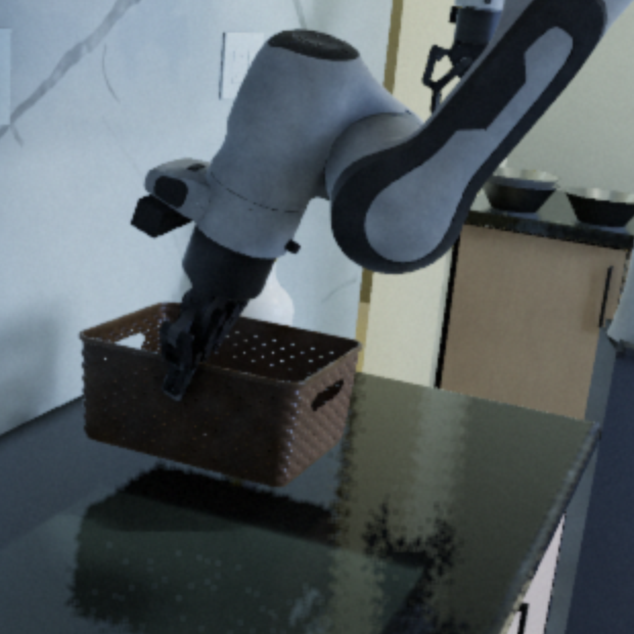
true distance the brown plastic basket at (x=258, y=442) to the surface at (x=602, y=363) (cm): 92.6
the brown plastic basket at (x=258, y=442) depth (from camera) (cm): 103.8
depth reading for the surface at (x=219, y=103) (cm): 155.0
